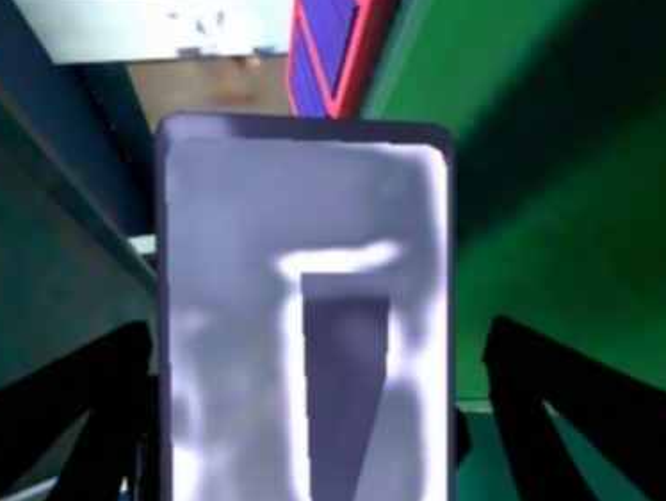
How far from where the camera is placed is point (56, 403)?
0.062 meters

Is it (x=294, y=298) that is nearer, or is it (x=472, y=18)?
(x=294, y=298)

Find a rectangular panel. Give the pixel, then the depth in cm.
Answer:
(291, 309), 10.3 cm

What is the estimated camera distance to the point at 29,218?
16.25 inches

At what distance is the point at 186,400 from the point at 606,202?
0.262m

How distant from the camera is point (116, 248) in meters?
0.657

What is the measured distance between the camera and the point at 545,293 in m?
0.298

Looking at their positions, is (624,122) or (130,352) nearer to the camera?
(130,352)

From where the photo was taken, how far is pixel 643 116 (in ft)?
0.697

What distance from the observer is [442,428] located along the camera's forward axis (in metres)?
0.115

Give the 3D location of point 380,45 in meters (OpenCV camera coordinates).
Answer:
(0.057, -0.259, 0.474)

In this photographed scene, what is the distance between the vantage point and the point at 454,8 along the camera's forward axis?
1.110ft

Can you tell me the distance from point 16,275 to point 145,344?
39.2 cm

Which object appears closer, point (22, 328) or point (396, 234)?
point (396, 234)

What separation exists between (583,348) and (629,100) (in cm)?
16.4

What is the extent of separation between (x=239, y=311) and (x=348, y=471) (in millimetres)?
56

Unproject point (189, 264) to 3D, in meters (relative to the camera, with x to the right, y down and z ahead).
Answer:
(-0.038, 0.004, 0.097)

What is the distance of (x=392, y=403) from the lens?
4.37 inches
